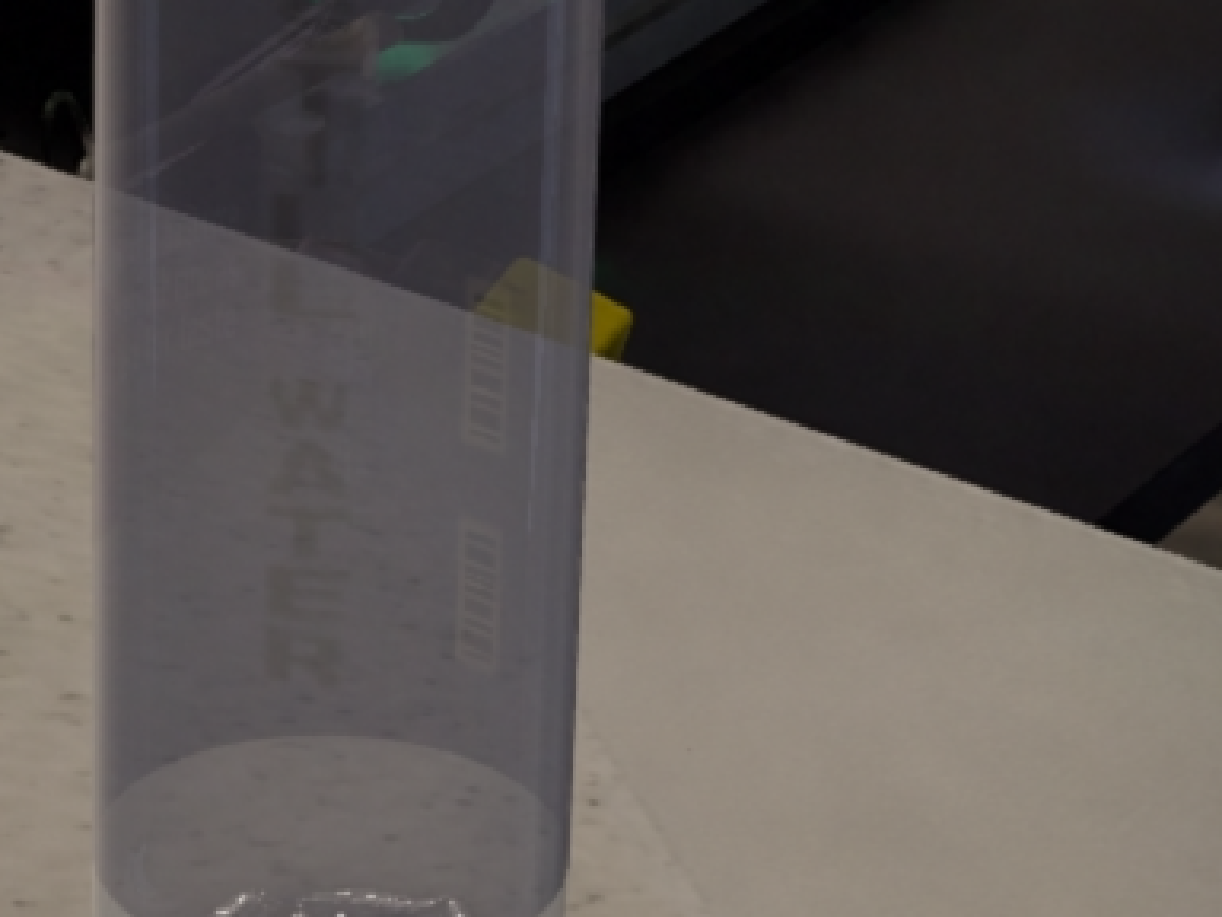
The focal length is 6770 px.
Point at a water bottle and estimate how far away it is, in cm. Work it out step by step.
Position in the image: (265, 698)
Opposite edges: (92, 506), (581, 512)
Apparent size = sqrt((581 - 92)^2 + (512 - 506)^2) = 489 px
Actual size: about 7.1 cm
Depth = focal length * actual size / apparent size = 6770 * 7.1 / 489 = 98.3 cm
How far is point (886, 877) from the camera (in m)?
1.076
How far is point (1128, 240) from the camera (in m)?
1.636
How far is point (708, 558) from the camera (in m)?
1.171
